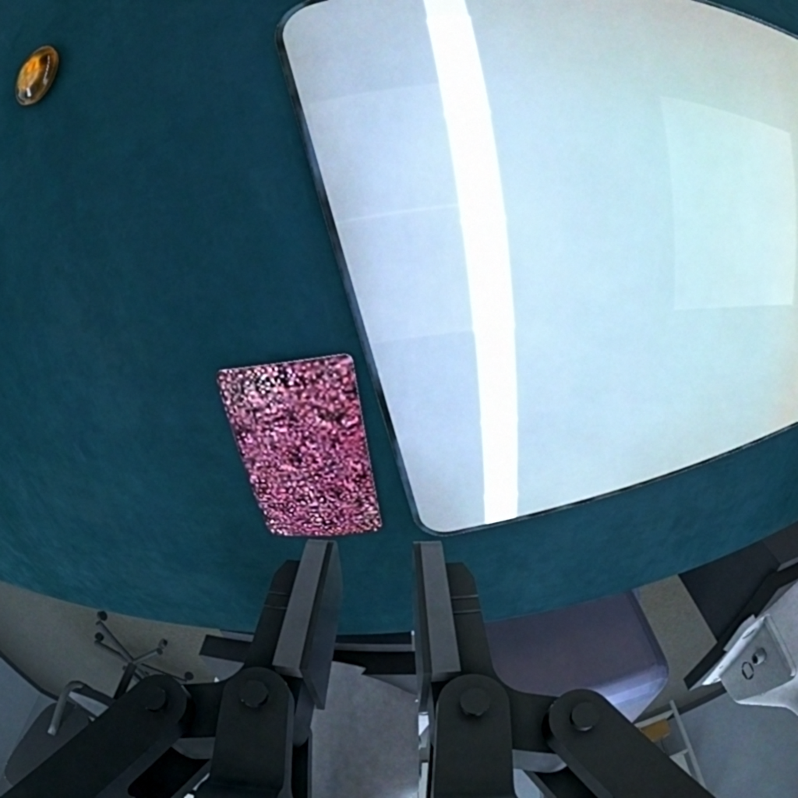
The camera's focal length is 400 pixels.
The lateral move that lines the hand up with the playing card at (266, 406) is 4.7 cm to the left.
Relative to my fingers, the spot at (747, 168) is on my right.
The left/right displacement of the spot at (402, 542) relative to the tool tip is 0.8 cm to the right.
Relative to my fingers, the spot at (609, 483) is on my right.
